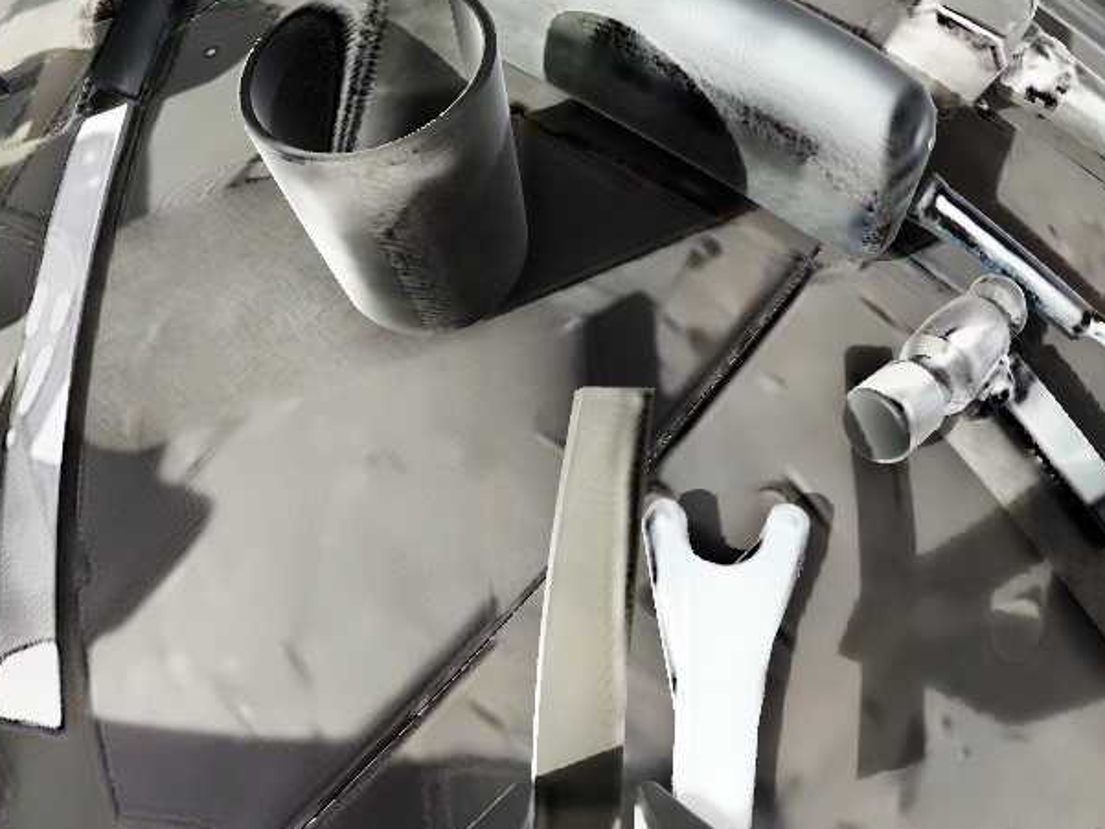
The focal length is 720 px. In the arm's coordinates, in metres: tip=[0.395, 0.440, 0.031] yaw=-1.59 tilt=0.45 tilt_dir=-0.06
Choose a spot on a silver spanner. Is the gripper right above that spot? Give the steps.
Silver spanner: pixel (721, 723)
Spot straight below the gripper: (575, 761)
Gap right in the image ≈ 0.035 m
Gap up in the image ≈ 0.009 m
Image right, in the arm's axes = (cos(yaw), sin(yaw)) = (cos(-1.59), sin(-1.59)) = (-0.019, -1.000)
Image up, in the arm's axes = (-sin(yaw), cos(yaw)) = (1.000, -0.019)
Move = gap right * image right + gap up * image up = 0.035 * (-0.019, -1.000) + 0.009 * (1.000, -0.019) = (0.008, -0.035) m
Goal = tip + move = (0.395, 0.440) + (0.008, -0.035) = (0.403, 0.405) m
Distance to move = sqrt(0.008^2 + (-0.035)^2) = 0.036 m
Lined up (within 0.02 m)? 0.036 >= 0.02, so no
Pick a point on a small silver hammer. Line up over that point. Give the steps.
Small silver hammer: pixel (993, 405)
Spot straight below the gripper: (575, 761)
Gap right in the image ≈ 0.113 m
Gap up in the image ≈ 0.082 m
Image right, in the arm's axes = (cos(yaw), sin(yaw)) = (cos(-1.59), sin(-1.59)) = (-0.019, -1.000)
Image up, in the arm's axes = (-sin(yaw), cos(yaw)) = (1.000, -0.019)
Move = gap right * image right + gap up * image up = 0.113 * (-0.019, -1.000) + 0.082 * (1.000, -0.019) = (0.080, -0.115) m
Goal = tip + move = (0.395, 0.440) + (0.080, -0.115) = (0.475, 0.325) m
Distance to move = sqrt(0.080^2 + (-0.115)^2) = 0.140 m
Lined up to begin with (within 0.02 m)? 0.140 >= 0.02, so no
